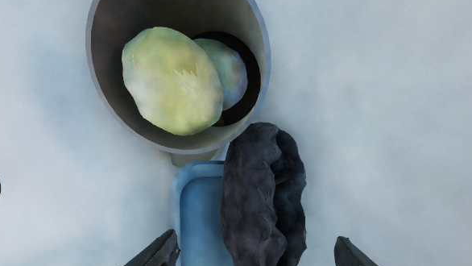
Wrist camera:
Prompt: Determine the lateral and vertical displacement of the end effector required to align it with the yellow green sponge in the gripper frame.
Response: Left by 30 mm, up by 78 mm

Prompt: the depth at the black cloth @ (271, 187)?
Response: Roughly 100 mm

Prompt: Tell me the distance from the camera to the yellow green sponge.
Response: Roughly 81 mm

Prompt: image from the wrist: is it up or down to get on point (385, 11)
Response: Up

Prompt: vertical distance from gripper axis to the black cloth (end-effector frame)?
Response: Up by 22 mm

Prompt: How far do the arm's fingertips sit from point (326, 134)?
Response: Roughly 101 mm

